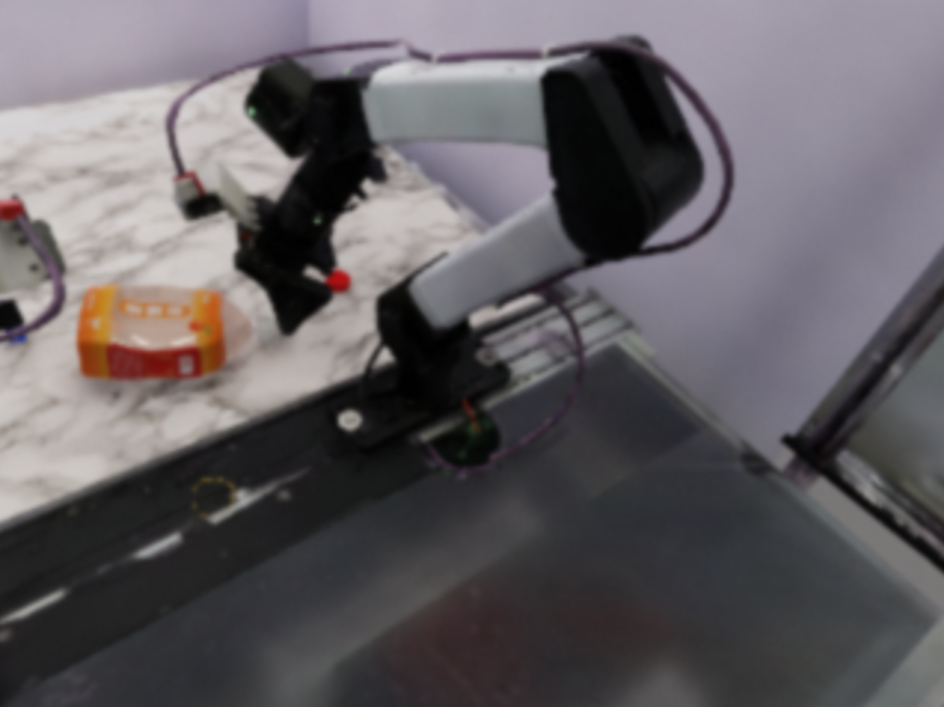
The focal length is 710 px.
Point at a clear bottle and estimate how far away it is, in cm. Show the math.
Location: (123, 325)
Edge pixels: (77, 332), (258, 332)
Apparent size = 258 - 77 = 181 px
Real size ≈ 17.5 cm
Distance from the camera = focal length × real size / apparent size = 710 × 17.5 / 181 = 68.6 cm
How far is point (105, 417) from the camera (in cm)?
70.4
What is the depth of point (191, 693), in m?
0.54
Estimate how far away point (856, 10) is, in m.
0.58
